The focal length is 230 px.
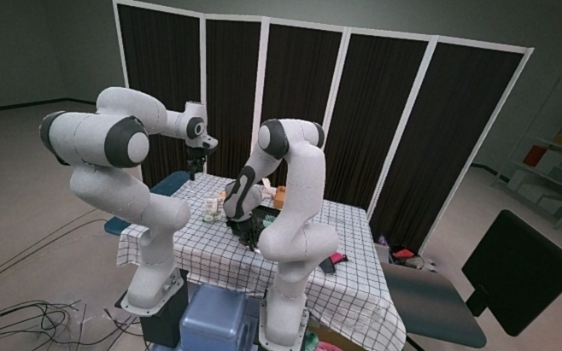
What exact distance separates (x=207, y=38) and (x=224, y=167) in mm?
986

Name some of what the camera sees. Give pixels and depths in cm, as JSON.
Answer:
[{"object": "office chair", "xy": [526, 282], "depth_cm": 107.2}, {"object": "white bag", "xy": [212, 210], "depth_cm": 122.2}]

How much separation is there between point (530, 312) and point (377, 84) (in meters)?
1.340

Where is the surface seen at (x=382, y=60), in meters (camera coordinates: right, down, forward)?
(0.618, -0.709, 1.466)

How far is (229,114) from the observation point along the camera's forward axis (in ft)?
5.889

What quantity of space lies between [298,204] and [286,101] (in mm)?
1166

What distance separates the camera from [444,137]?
5.306 ft

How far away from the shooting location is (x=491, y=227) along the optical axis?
129.8 centimetres

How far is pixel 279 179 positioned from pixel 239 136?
479 mm

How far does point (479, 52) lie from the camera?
1.394 meters

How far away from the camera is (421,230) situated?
1968 millimetres

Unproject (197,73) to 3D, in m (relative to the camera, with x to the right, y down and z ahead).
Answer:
(-0.637, -0.773, 1.748)

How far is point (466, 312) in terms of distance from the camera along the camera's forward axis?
1273 mm

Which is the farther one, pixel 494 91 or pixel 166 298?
pixel 494 91

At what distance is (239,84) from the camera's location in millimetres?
1662

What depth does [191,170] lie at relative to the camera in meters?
0.980

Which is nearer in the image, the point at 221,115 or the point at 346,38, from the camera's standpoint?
the point at 346,38

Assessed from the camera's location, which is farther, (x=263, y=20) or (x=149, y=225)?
(x=263, y=20)
